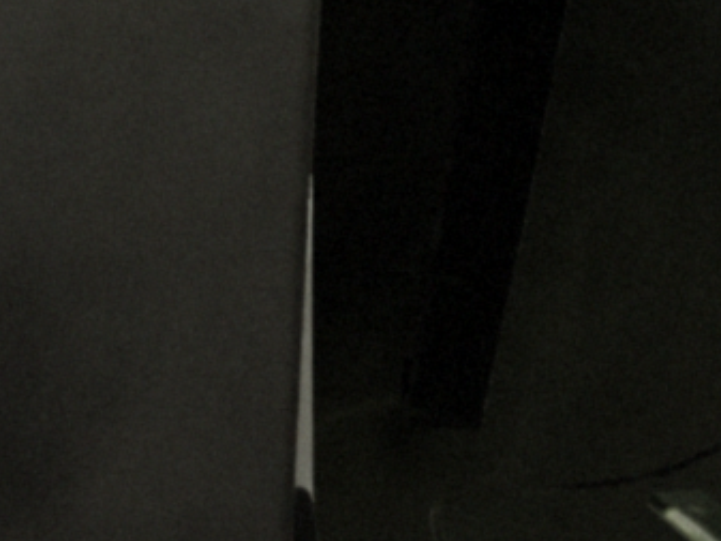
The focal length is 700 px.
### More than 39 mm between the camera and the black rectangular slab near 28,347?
Yes.

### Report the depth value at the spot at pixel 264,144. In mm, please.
103

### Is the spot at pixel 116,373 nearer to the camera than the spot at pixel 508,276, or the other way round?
spot at pixel 116,373

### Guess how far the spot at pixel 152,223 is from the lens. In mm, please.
99

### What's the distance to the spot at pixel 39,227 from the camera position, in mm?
94

